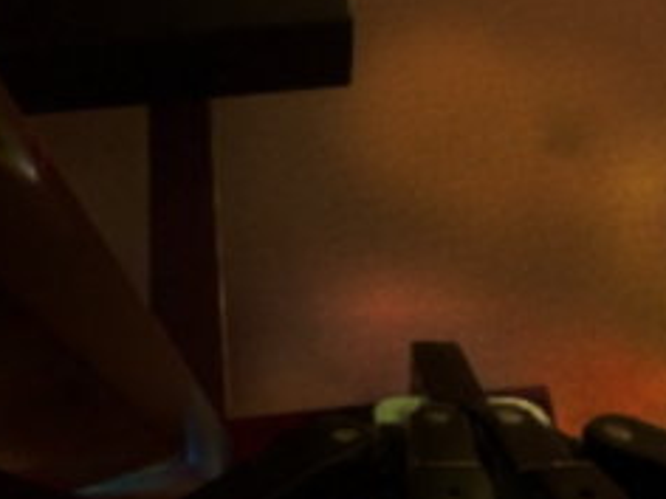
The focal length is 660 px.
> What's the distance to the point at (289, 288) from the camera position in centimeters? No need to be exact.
73 centimetres
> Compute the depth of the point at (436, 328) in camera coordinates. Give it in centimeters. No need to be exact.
71 centimetres
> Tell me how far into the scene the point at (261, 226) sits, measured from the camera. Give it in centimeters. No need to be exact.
77 centimetres
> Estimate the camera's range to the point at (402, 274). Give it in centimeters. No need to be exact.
74 centimetres
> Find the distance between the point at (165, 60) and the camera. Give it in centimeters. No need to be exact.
63 centimetres
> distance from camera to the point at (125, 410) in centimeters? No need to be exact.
23 centimetres
